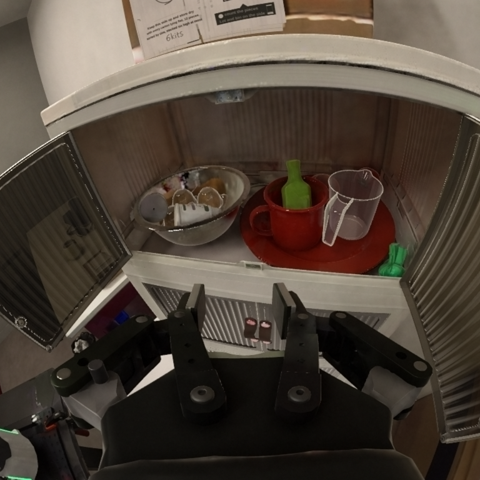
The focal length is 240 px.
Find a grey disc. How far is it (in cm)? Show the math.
Location: (156, 203)
Edge pixels: (147, 195), (160, 221)
Span in pixels = √((160 - 147)² + (221 - 195)²) = 29 px
Actual span ≈ 4.5 cm
Distance from the camera = focal length · actual span / span in pixels = 240 · 4.5 / 29 = 37.2 cm
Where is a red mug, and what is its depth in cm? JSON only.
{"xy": [307, 226], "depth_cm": 30.6}
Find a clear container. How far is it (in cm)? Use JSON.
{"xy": [343, 206], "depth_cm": 28.7}
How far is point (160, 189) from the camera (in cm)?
43.1
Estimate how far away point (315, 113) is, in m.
0.381
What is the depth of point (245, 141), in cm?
46.1
